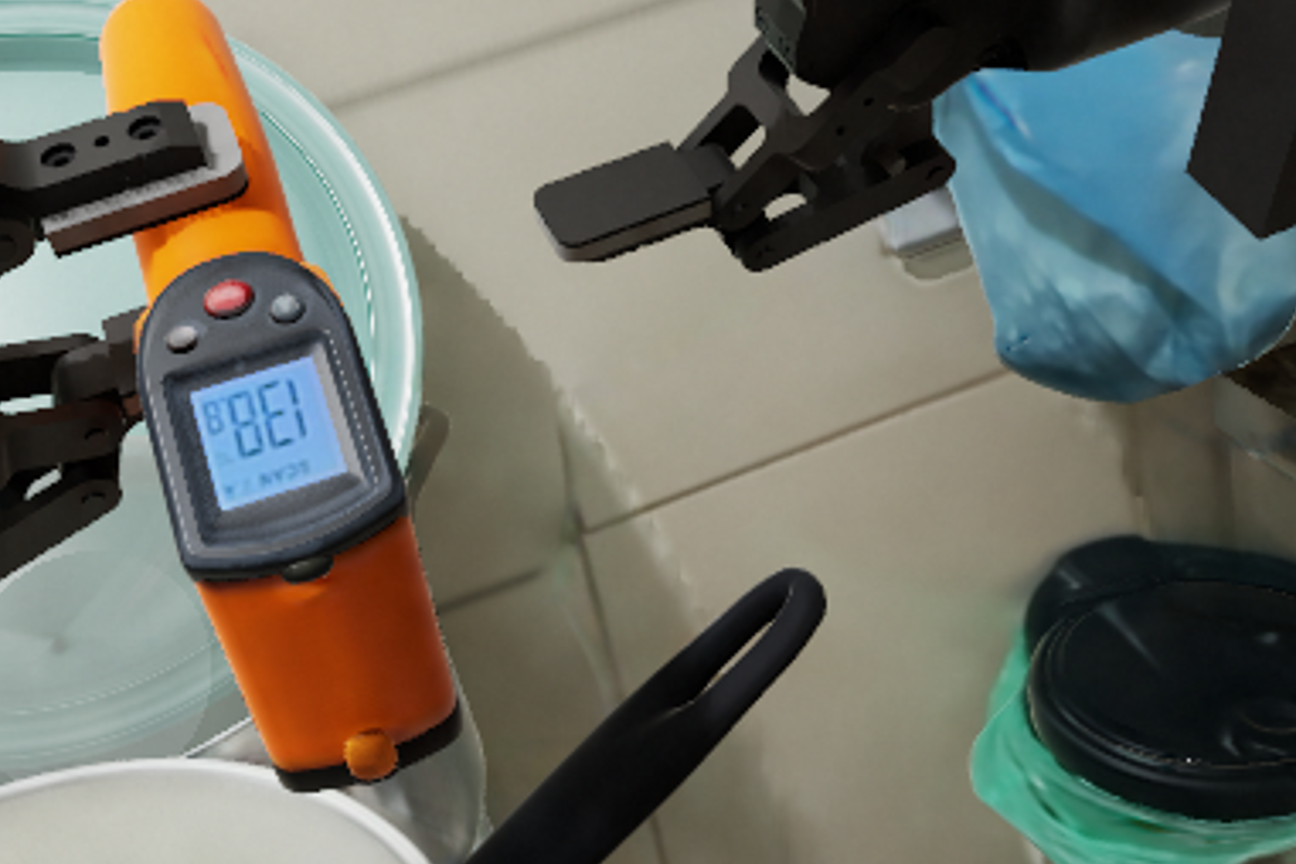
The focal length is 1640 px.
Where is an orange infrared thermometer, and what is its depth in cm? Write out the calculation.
Position in the image: (216, 392)
Edges: (142, 417), (363, 362)
Span in the image = sqrt((363 - 142)^2 + (417 - 362)^2) = 228 px
True span: about 3.8 cm
Distance = focal length * true span / span in the image = 1640 * 3.8 / 228 = 27.3 cm
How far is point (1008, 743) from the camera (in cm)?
99.2
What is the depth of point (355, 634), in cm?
27.8
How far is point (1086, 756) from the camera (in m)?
0.93
